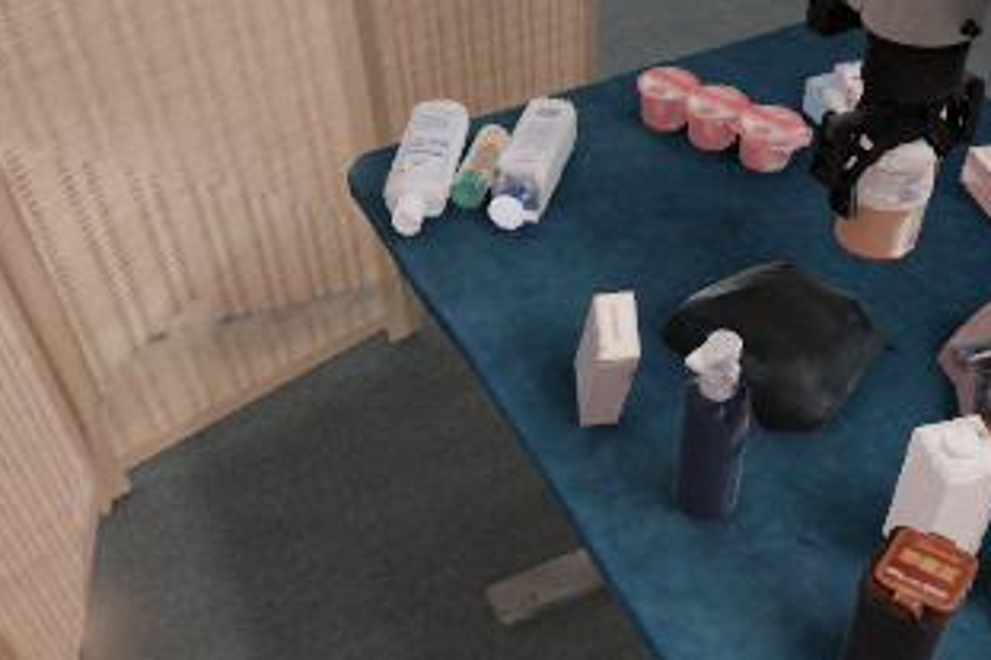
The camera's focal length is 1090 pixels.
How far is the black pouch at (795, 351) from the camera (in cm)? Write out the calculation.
Real span ≈ 16.0 cm
Opposite edges: (716, 283), (847, 396)
Span in the image = √((847 − 716)² + (396 − 283)²) = 173 px
Depth = focal length × real span ÷ span in the image = 1090 × 16.0 ÷ 173 = 100.8 cm
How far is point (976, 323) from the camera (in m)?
0.965
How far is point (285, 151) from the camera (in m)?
1.766
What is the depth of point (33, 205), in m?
1.559
